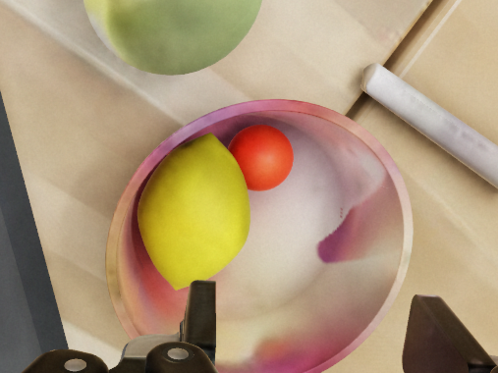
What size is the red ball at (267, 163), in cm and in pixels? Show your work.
Physical size: about 2.7 cm
Opposite edges: (249, 126), (278, 185)
Size in the image = sqrt((278 - 249)^2 + (185 - 126)^2) = 66 px
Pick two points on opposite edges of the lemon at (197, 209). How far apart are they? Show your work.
Physical size: about 4.6 cm
Opposite edges: (142, 237), (246, 185)
Size in the image = sqrt((246 - 142)^2 + (237 - 185)^2) = 116 px
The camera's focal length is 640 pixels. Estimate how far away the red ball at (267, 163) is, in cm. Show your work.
Depth = focal length * physical size / size in the image = 640 * 2.7 / 66 = 26.2 cm
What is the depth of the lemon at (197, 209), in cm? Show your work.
Depth = focal length * physical size / size in the image = 640 * 4.6 / 116 = 25.4 cm
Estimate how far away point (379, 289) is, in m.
0.267
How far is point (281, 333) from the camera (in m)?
0.290
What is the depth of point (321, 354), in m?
0.271
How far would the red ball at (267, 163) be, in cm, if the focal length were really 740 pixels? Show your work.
Depth = focal length * physical size / size in the image = 740 * 2.7 / 66 = 30.3 cm
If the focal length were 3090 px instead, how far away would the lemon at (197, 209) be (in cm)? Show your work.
Depth = focal length * physical size / size in the image = 3090 * 4.6 / 116 = 122.5 cm
